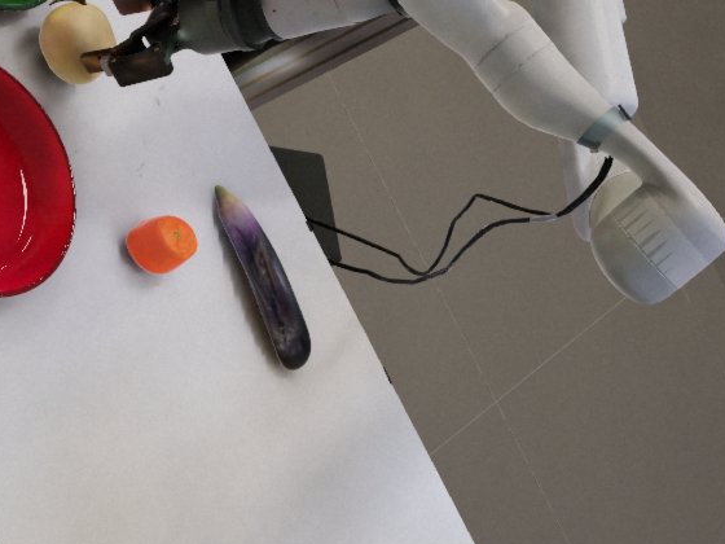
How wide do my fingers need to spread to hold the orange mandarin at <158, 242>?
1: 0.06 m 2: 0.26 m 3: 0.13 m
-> 1
